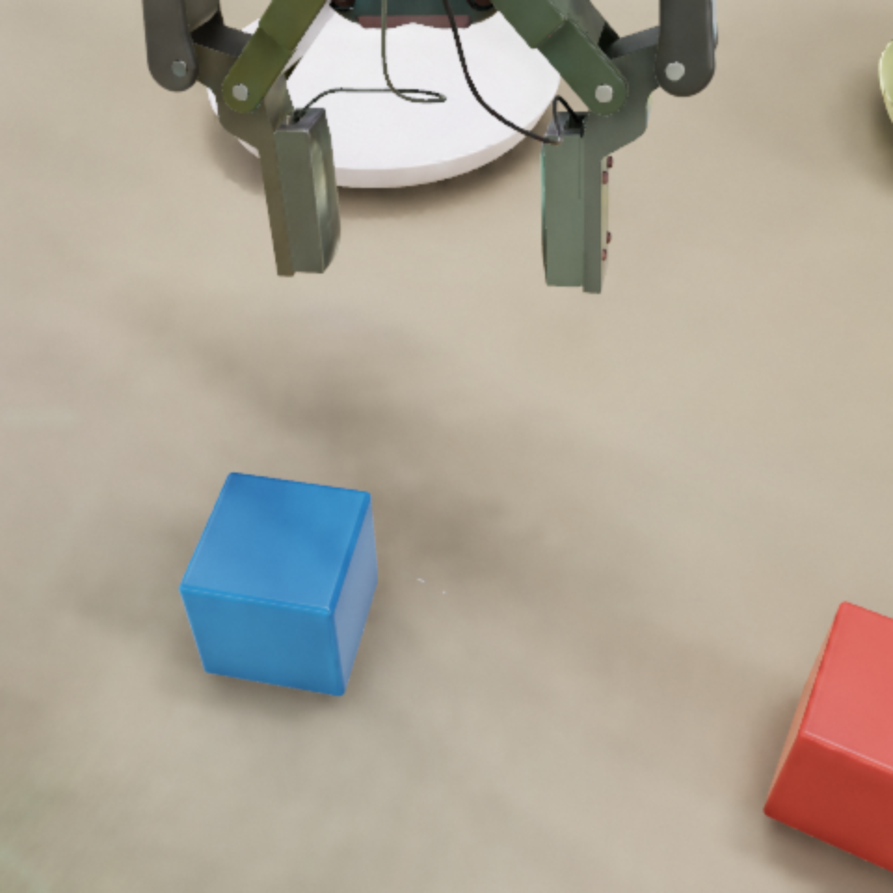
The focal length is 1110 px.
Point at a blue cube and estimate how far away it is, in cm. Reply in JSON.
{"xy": [306, 614], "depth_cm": 33.0}
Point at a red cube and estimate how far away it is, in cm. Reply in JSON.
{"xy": [860, 750], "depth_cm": 29.3}
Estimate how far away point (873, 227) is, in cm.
52.2
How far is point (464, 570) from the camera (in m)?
0.398
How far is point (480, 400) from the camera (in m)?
0.455
